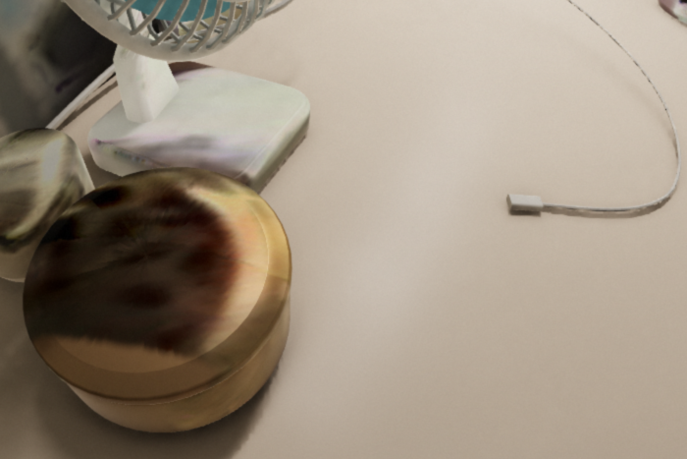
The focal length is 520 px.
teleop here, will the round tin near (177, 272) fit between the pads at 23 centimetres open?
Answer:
yes
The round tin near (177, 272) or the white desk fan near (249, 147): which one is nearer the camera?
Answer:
the round tin
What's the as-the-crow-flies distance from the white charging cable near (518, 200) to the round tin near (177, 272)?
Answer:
21.0 centimetres
